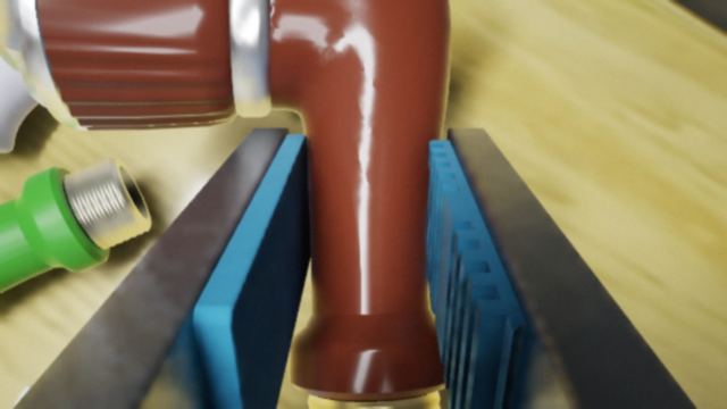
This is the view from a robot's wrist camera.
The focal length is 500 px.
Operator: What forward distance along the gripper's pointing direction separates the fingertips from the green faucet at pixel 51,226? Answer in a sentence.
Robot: Projected onto the approach axis, the distance from the fingertips to the green faucet at pixel 51,226 comes to 0.02 meters.
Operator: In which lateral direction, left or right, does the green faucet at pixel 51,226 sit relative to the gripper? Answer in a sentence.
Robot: Relative to the gripper, the green faucet at pixel 51,226 is on the left.
